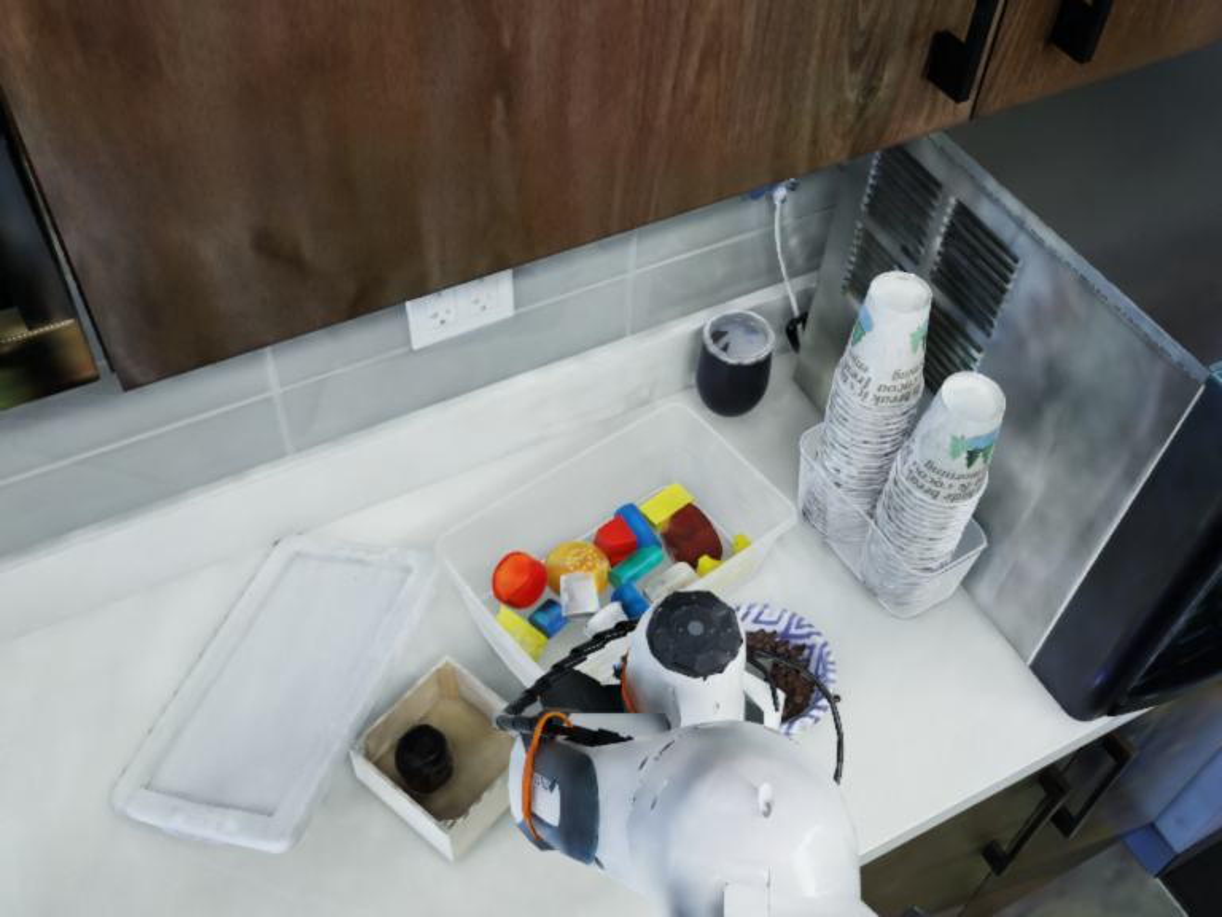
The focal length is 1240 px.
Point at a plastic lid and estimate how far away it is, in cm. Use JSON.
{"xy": [317, 661], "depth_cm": 122.2}
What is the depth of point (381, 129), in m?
0.651
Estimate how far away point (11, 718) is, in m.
1.222
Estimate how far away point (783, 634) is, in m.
1.294
